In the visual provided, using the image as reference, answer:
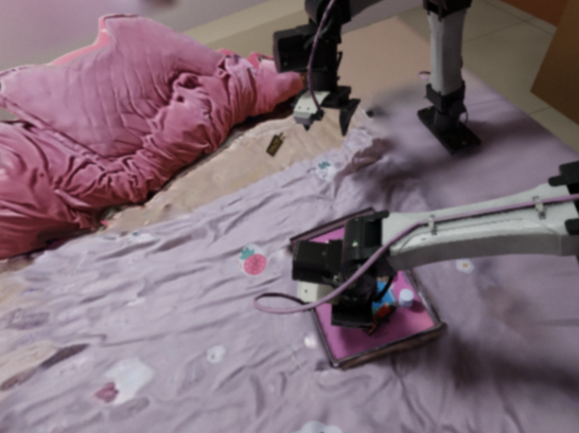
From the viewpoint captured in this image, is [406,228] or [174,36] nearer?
[406,228]

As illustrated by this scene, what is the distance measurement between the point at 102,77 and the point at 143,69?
14.2 centimetres

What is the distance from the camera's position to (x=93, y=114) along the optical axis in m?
1.00

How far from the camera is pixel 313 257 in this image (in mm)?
461

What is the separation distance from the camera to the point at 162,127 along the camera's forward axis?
1.02 m

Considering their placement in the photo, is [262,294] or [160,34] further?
[160,34]

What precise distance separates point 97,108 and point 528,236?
116.6cm

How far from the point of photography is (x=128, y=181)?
1.00m

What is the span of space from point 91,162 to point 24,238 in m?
0.30

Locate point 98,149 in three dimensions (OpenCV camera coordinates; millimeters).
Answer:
(-627, -218, 1014)

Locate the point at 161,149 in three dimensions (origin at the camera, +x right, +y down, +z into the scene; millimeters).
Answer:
(-420, -219, 1025)

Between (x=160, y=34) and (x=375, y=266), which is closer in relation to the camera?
(x=375, y=266)

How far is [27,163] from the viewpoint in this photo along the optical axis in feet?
2.98

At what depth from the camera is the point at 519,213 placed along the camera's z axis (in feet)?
1.05

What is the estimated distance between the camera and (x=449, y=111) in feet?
2.69

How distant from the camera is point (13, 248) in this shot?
0.95 meters

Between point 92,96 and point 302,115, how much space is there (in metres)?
0.78

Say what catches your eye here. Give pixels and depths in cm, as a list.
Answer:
- crumpled pink fabric [39, 169]: 90.6 cm
- shallow rectangular tray [438, 318]: 62.3 cm
